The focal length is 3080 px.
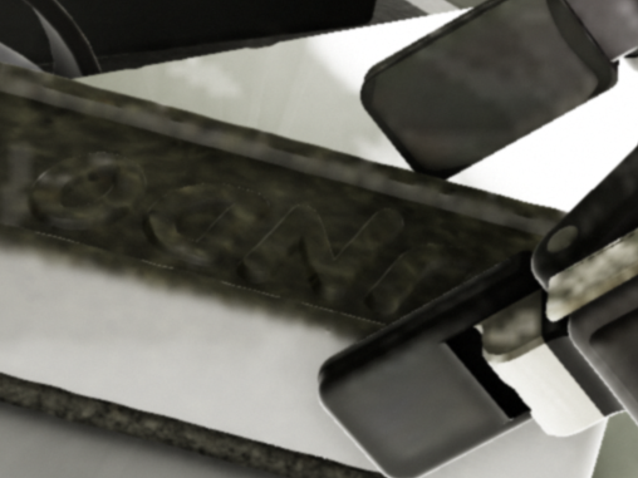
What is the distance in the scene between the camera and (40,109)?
1.607ft

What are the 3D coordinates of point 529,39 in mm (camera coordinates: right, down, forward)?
(34, -32, 494)

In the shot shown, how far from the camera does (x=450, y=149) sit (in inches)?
19.94

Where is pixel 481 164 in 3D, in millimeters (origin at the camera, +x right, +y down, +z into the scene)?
(29, -13, 558)

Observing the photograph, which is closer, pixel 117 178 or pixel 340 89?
pixel 117 178

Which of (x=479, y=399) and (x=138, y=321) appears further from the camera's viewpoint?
(x=138, y=321)

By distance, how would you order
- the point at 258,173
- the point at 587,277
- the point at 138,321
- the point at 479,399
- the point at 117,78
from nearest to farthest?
the point at 587,277, the point at 479,399, the point at 138,321, the point at 258,173, the point at 117,78

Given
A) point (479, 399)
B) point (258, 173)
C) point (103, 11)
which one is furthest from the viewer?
point (103, 11)

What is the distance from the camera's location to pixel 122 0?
0.707m

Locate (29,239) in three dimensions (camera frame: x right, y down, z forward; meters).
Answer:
(-0.043, 0.000, 0.457)

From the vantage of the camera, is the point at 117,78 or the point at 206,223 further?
the point at 117,78

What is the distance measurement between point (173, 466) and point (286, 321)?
0.030 metres

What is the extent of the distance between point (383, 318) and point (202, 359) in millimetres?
28

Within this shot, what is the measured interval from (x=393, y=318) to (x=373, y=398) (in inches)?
1.41

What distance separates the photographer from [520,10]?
49.2cm

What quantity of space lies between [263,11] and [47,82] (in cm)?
24.3

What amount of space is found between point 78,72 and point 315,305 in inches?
5.93

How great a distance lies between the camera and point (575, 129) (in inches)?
22.66

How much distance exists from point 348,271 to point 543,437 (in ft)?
0.129

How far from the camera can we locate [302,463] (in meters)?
0.469

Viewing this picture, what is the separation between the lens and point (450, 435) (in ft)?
1.430

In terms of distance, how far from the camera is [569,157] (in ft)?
1.861

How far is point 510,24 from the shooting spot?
0.493 m
